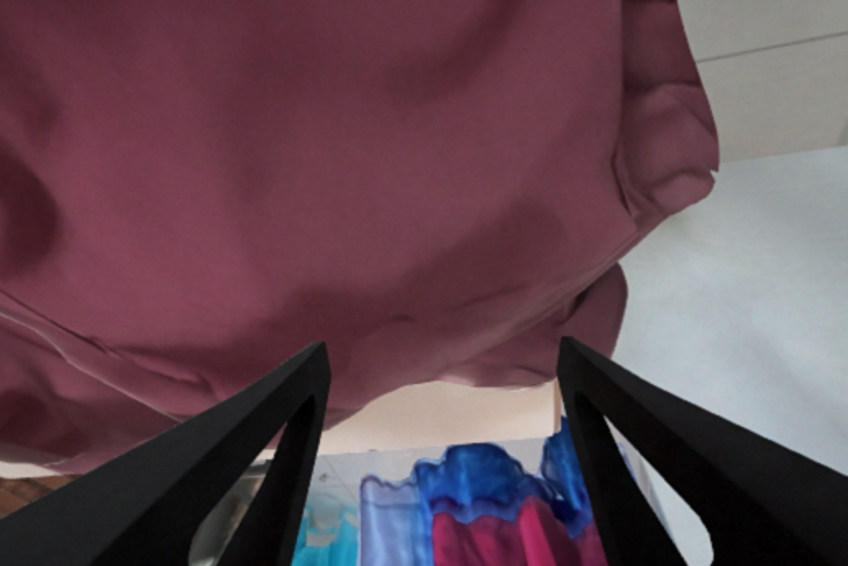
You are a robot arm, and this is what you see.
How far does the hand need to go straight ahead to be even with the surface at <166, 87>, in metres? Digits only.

0.046

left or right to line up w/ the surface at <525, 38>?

right

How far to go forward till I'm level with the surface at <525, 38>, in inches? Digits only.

1.7

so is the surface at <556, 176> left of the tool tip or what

No

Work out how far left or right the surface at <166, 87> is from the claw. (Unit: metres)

0.089 left

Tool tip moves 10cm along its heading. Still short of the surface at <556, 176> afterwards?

No

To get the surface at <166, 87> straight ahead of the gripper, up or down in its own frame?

up

